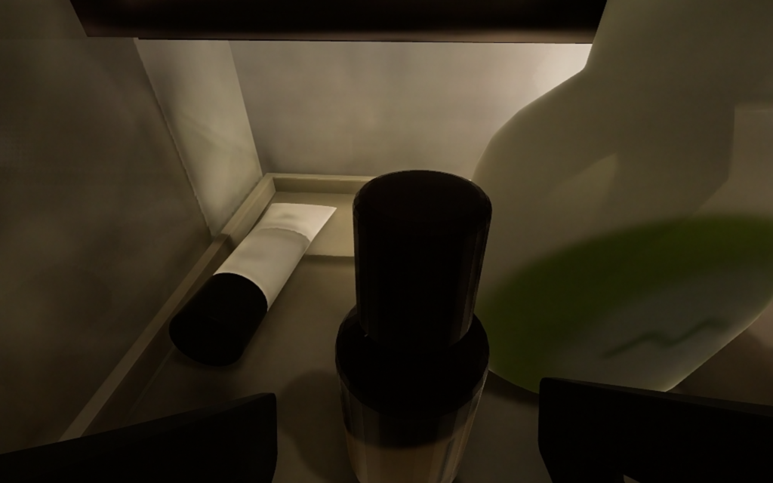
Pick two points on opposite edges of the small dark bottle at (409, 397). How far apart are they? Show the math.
Actual size ≈ 2.7 cm
Edges: (339, 392), (478, 402)
Apparent size = √((478 - 339)² + (402 - 392)²) = 139 px
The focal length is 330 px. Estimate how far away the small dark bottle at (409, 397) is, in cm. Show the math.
Distance from the camera = focal length · actual size / apparent size = 330 · 2.7 / 139 = 6.4 cm
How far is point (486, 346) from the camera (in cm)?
6.6
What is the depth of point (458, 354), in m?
0.059
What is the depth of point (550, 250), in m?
0.074
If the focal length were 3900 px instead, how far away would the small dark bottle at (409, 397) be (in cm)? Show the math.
Distance from the camera = focal length · actual size / apparent size = 3900 · 2.7 / 139 = 75.8 cm
